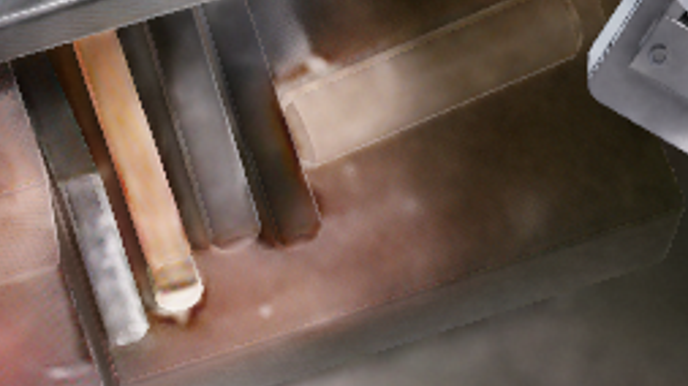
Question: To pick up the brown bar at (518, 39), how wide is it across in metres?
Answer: 0.04 meters

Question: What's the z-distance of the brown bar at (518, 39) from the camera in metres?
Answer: 1.55 meters

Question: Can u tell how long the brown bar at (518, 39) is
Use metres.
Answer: 0.18 meters

